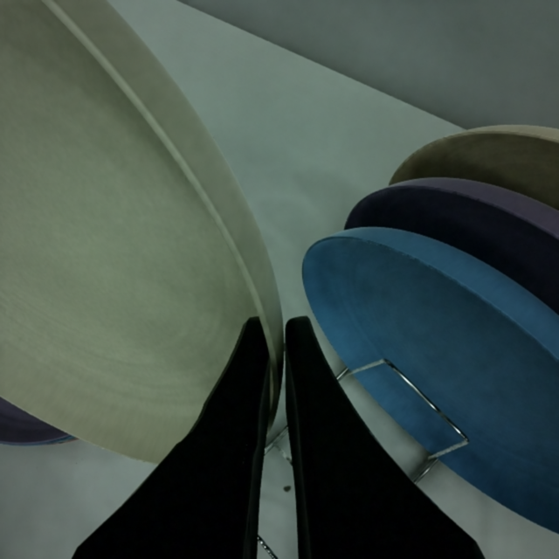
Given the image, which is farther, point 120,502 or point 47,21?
point 120,502

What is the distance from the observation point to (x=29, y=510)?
0.344m

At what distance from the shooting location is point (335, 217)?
394 mm

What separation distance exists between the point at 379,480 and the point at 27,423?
0.332 metres

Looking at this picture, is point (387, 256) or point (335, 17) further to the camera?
point (335, 17)

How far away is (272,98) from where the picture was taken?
434 millimetres

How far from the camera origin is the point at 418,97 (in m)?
0.420

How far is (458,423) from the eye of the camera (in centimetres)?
31.4

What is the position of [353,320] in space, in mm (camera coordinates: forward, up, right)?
(328, -28, 51)

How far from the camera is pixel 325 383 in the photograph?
0.090 m

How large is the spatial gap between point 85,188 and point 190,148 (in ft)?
0.218

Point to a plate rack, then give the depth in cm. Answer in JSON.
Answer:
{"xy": [421, 472], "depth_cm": 32.8}

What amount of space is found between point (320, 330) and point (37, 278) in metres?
0.230

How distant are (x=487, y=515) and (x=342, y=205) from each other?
25.2 centimetres

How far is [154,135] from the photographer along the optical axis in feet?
0.347

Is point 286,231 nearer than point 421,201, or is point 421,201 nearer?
point 421,201

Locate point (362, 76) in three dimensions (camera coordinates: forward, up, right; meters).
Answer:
(0.436, 0.188, 0.076)

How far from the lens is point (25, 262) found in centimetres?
17.2
